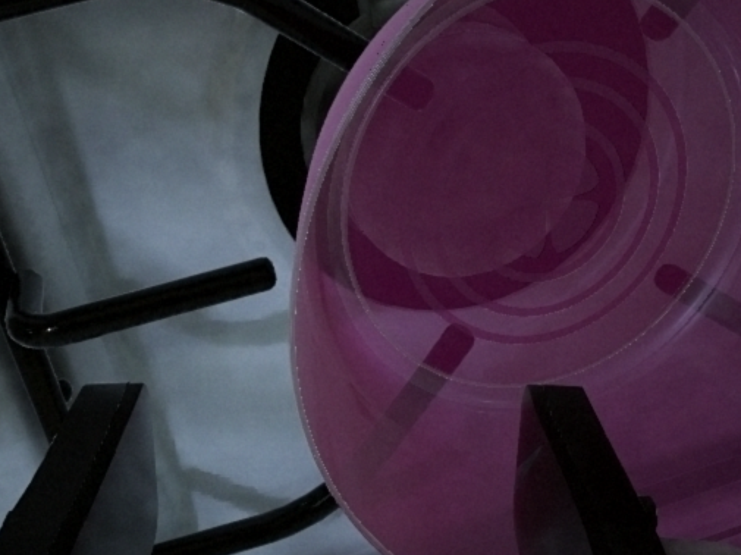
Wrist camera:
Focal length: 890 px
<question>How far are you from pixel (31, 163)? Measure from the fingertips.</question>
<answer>11.5 centimeters.</answer>
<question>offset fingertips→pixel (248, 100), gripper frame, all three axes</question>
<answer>Left: 2.1 centimeters, up: 2.2 centimeters, forward: 10.7 centimeters.</answer>
